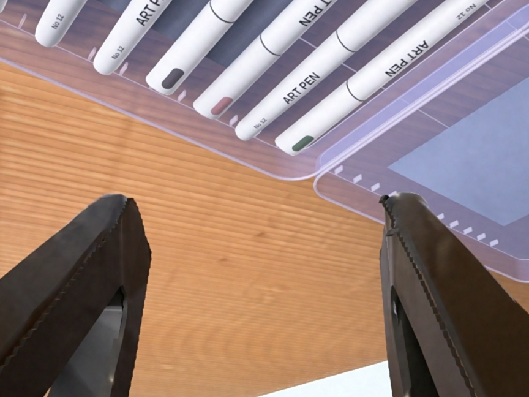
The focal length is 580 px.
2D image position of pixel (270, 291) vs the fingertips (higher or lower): lower
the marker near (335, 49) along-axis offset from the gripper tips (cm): 15
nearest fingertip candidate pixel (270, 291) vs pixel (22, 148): pixel (22, 148)
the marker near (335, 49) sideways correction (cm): 2 right
